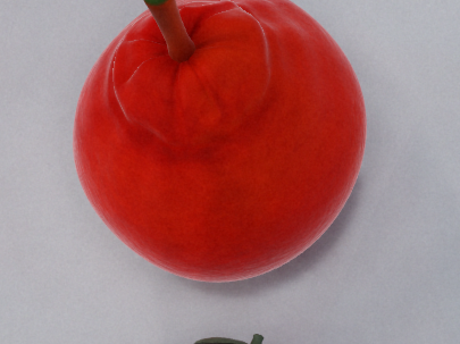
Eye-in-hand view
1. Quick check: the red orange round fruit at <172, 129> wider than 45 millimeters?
yes
